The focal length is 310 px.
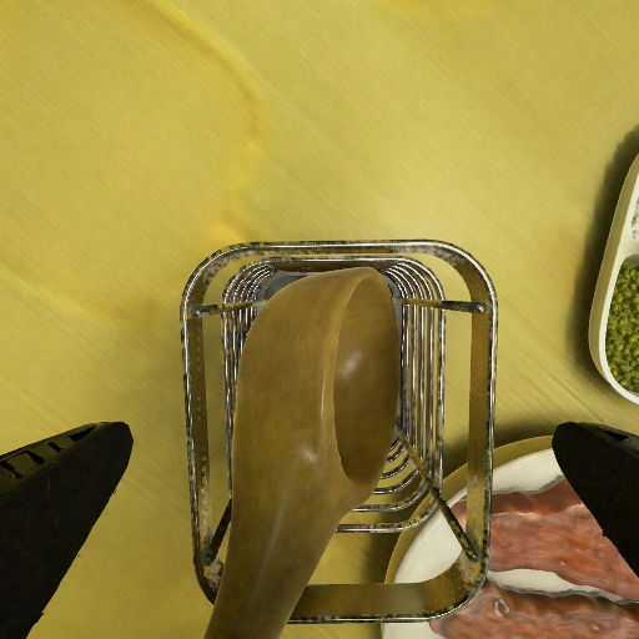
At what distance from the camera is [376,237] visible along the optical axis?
0.174 metres

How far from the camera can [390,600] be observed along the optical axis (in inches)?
3.31

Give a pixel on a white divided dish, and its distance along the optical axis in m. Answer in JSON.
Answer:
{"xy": [617, 241], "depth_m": 0.157}

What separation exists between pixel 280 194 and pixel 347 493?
5.90 inches

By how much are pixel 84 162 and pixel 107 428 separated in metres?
0.178

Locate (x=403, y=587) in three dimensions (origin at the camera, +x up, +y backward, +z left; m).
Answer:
(-0.077, -0.088, -0.024)

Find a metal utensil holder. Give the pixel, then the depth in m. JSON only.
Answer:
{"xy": [421, 600], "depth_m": 0.084}

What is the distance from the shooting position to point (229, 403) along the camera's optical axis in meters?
0.106

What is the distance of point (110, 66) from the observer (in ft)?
0.545

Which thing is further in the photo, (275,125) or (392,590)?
(275,125)

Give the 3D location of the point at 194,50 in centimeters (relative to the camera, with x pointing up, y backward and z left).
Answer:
(14.6, -16.5, 6.8)

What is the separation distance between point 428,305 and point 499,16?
177mm

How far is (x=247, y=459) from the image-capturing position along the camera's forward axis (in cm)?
8.1

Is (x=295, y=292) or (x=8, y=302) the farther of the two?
(x=8, y=302)

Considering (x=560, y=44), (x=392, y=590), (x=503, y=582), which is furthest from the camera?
(x=503, y=582)

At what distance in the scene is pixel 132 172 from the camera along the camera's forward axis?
0.560 ft

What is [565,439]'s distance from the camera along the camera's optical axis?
0.065 meters

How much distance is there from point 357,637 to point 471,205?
276 millimetres

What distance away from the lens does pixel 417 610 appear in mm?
81

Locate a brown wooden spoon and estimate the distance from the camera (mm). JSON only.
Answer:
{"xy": [346, 419], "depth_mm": 148}
